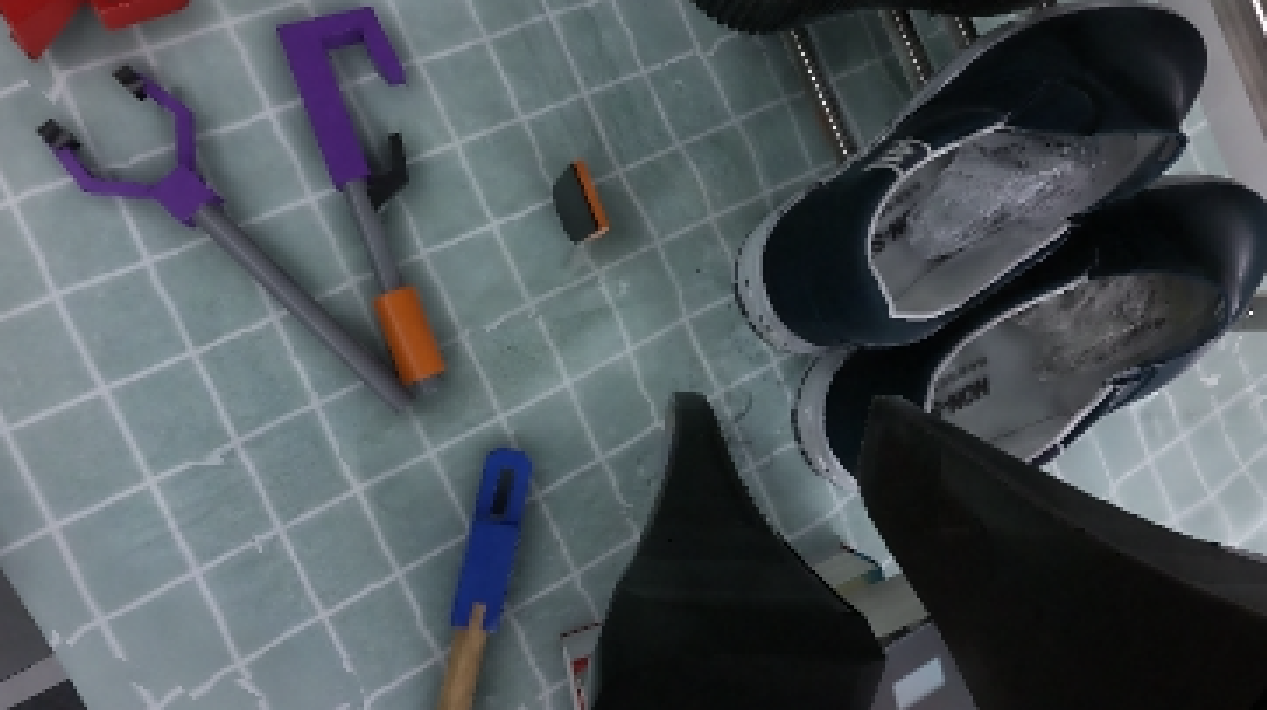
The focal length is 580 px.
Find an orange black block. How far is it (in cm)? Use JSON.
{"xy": [586, 211], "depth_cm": 27.5}
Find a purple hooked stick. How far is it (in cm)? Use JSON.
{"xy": [393, 309], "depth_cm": 27.7}
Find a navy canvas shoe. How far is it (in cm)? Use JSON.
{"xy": [1041, 173], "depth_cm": 23.0}
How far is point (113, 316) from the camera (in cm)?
26.8
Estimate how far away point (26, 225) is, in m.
0.26
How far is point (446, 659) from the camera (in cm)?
29.3
